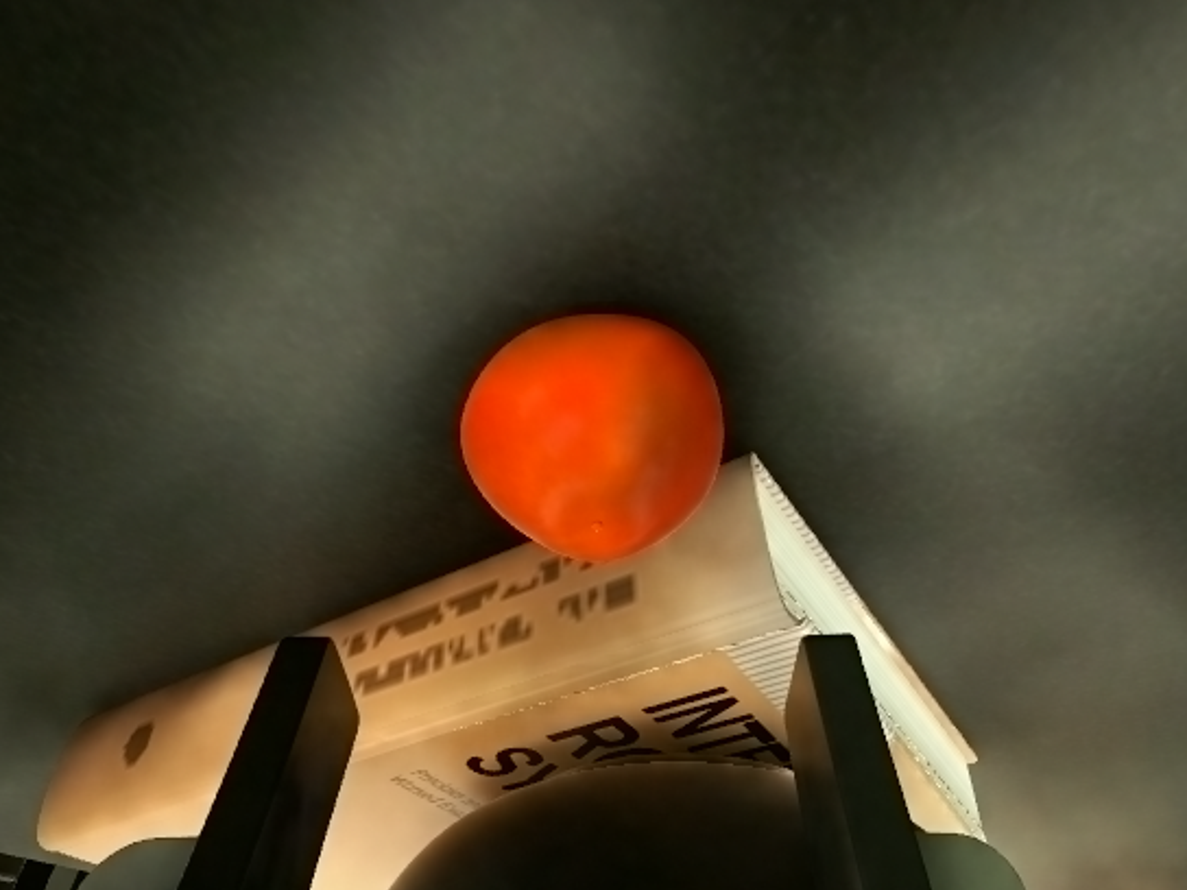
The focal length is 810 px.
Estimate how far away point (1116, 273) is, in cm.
15.3
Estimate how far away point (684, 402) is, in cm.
13.6
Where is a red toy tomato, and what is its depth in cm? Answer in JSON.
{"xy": [566, 472], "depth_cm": 13.3}
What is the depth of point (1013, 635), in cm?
24.0
